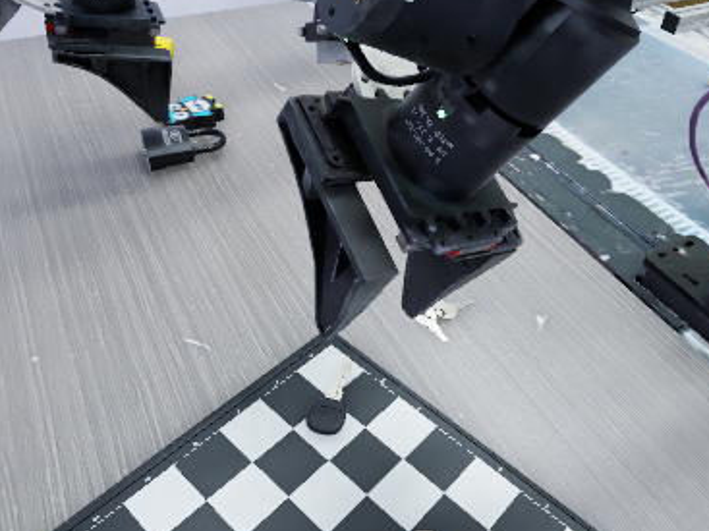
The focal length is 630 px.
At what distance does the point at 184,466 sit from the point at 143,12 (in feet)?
1.36

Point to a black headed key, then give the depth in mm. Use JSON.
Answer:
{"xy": [325, 412], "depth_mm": 443}

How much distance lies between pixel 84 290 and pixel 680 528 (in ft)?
1.66

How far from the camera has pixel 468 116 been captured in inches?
10.29

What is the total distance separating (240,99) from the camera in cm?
82.4

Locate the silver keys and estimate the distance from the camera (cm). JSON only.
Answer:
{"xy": [443, 313], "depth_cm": 54.3}

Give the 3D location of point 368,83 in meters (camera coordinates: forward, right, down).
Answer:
(0.315, 0.007, -0.091)

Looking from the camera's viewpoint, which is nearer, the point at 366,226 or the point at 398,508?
the point at 366,226

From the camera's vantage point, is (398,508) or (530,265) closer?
(398,508)

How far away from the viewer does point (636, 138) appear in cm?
76.6

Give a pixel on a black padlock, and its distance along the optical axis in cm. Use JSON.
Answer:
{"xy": [161, 139], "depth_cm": 69.8}

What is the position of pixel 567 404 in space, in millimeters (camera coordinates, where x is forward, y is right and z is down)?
(479, 166, 108)

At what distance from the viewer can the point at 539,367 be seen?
0.51 m

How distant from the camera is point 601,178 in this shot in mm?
699

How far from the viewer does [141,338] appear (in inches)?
20.79

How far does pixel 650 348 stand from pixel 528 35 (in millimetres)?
377

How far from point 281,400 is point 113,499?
121 millimetres

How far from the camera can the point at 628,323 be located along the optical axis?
541 mm

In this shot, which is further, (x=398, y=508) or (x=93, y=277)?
(x=93, y=277)

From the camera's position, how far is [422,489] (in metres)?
0.41
